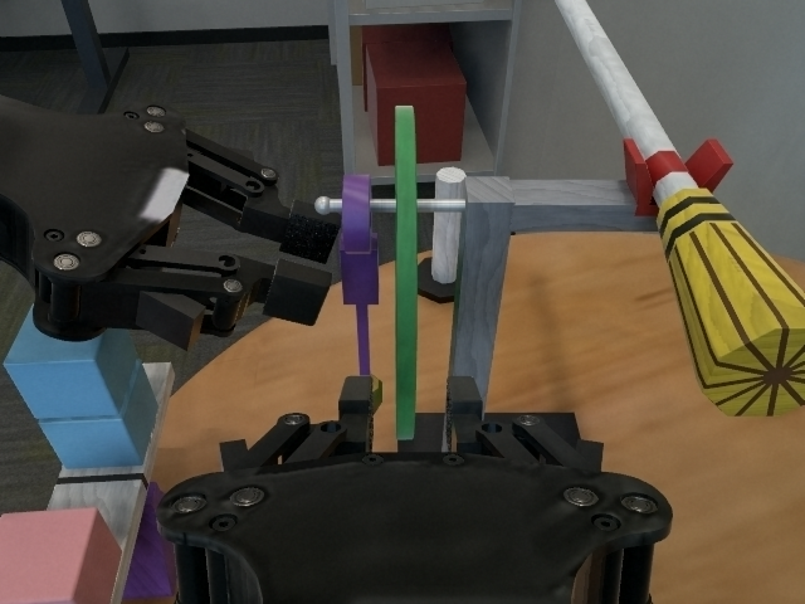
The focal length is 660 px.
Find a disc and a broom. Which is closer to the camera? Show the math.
Disc: pixel (405, 169), depth ≈ 19.4 cm
Broom: pixel (736, 307), depth ≈ 14.0 cm
Depths: 14.0 < 19.4
Answer: broom
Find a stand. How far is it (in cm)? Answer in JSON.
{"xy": [536, 200], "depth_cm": 19.7}
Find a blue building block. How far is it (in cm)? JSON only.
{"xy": [127, 428], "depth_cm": 24.3}
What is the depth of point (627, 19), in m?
0.98
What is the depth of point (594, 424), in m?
0.35
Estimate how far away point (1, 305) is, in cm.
154.2
